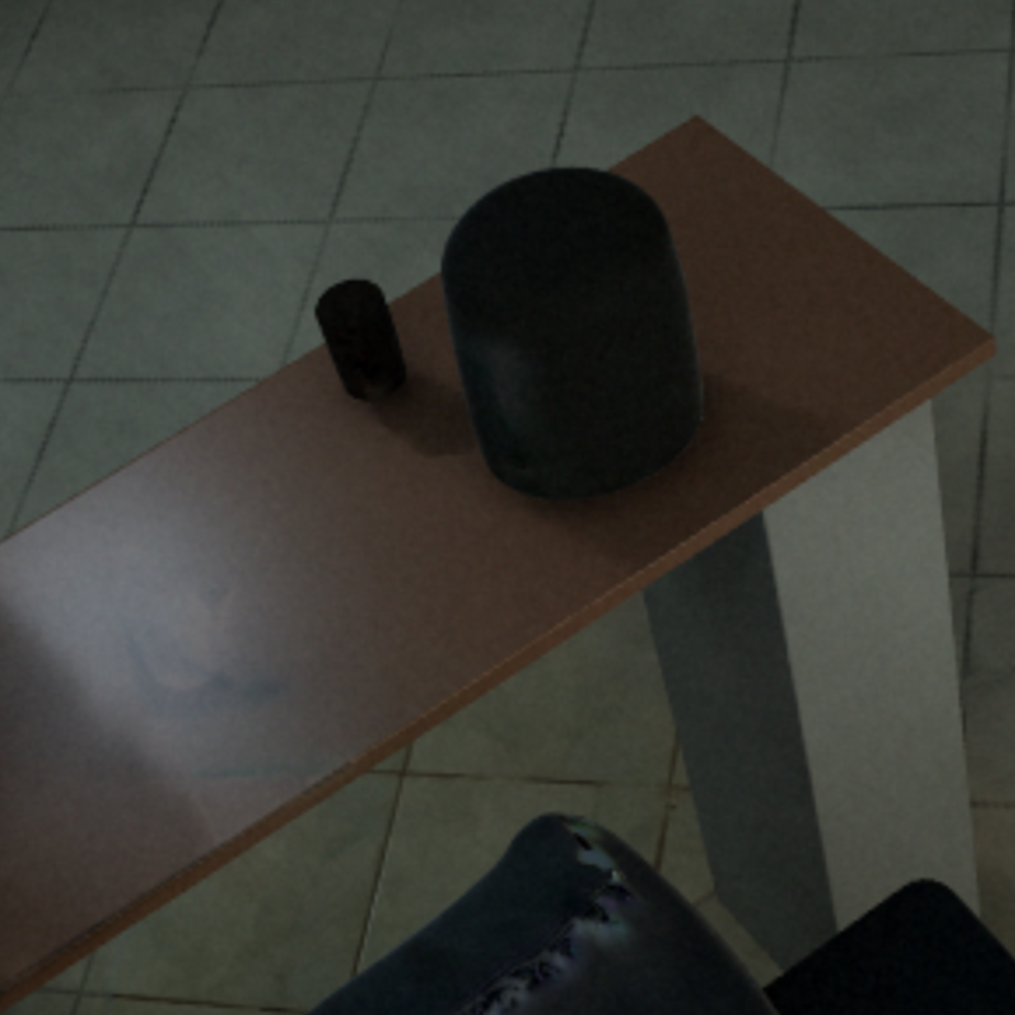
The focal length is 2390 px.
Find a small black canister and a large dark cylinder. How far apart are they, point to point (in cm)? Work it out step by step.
Small black canister: at (355, 341), depth ≈ 191.5 cm
Large dark cylinder: at (575, 337), depth ≈ 171.2 cm
Offset across the image ≈ 15.9 cm
Depth offset = 191.5 − 171.2 = 20.3 cm
Straight-line distance = √(offset across the image² + depth offset²) = √(15.9² + 20.3²) = 25.8 cm
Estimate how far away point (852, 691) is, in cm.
208.2
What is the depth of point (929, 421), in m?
1.91
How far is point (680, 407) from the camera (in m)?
1.82
